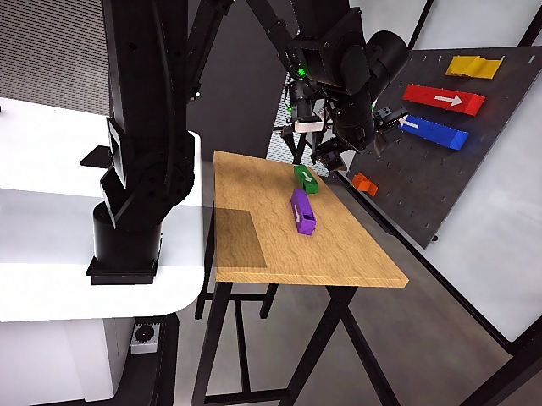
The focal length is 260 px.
How far back from the lens is the yellow hopper at (x=457, y=63)?
Answer: Approx. 505mm.
From where this photo was taken, how far away is the red chute at (x=462, y=99)?
Answer: Approx. 485mm.
checking depth order, the purple chute at (x=304, y=223) or the orange square container at (x=359, y=183) nearer the camera?
Answer: The purple chute.
For this image, determine the depth of the green chute at (x=300, y=172).
Answer: Approx. 741mm.
